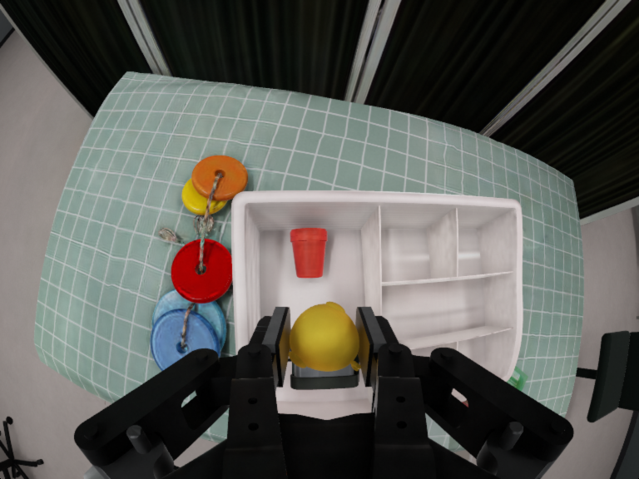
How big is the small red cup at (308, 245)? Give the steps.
Actual span ~ 3.4 cm
Edges: (308, 227), (308, 278)
Apparent span = 278 - 227 = 51 px
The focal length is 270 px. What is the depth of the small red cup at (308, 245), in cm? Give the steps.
Depth = focal length * actual span / apparent span = 270 * 3.4 / 51 = 18.0 cm
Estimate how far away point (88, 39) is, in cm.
37.3
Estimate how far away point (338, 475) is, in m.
0.043
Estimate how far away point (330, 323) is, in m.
0.117
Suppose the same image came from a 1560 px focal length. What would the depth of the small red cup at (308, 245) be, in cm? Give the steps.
Depth = focal length * actual span / apparent span = 1560 * 3.4 / 51 = 104.0 cm
